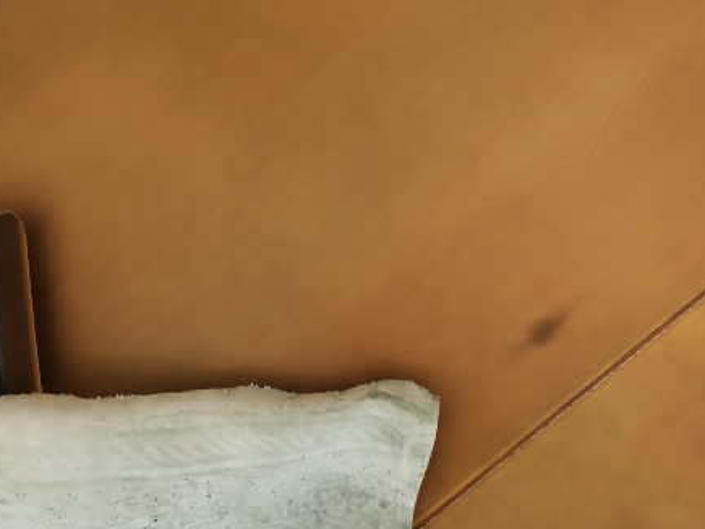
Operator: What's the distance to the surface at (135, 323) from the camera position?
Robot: About 20.4 cm.
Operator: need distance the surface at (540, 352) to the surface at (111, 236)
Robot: About 15.5 cm.
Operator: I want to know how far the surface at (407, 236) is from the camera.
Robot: About 20.5 cm.
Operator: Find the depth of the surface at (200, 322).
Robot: About 20.4 cm.
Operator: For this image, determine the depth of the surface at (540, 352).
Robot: About 20.4 cm.
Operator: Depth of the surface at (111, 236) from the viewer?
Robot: About 20.5 cm.
